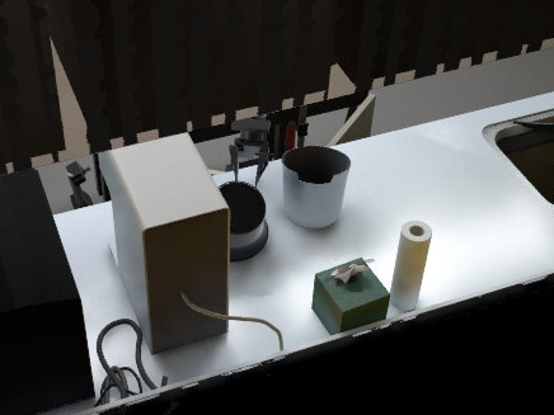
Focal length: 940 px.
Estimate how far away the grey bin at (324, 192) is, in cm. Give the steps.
Physical size ≈ 20.1 cm
Edges: (315, 146), (315, 228)
Size in pixels = 228 − 146 = 82 px
Depth = focal length × physical size / size in pixels = 940 × 20.1 / 82 = 230.4 cm
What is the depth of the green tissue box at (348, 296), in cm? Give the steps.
Physical size ≈ 13.7 cm
Edges: (338, 265), (359, 327)
Size in pixels = √((359 − 338)² + (327 − 265)²) = 65 px
Depth = focal length × physical size / size in pixels = 940 × 13.7 / 65 = 198.1 cm
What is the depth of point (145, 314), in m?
1.915
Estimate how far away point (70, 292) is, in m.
1.700
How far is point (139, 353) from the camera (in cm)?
197.2
